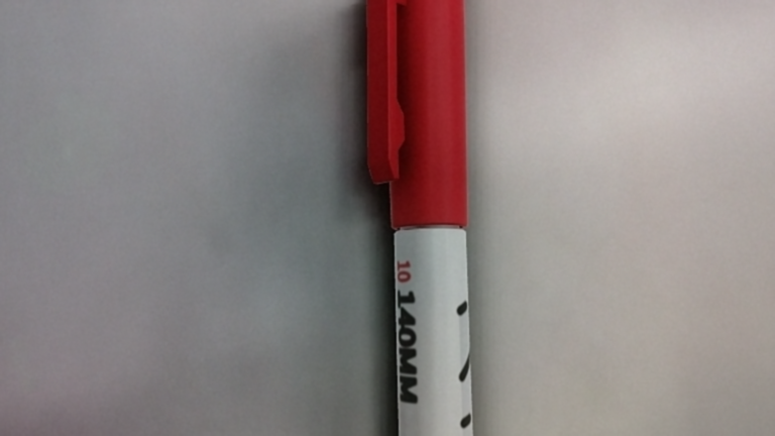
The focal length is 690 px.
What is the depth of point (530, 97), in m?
0.106
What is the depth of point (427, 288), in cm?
9.2
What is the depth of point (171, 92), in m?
0.108
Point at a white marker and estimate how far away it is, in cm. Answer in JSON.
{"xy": [442, 294], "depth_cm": 9.2}
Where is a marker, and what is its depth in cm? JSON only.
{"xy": [422, 179], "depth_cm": 9.3}
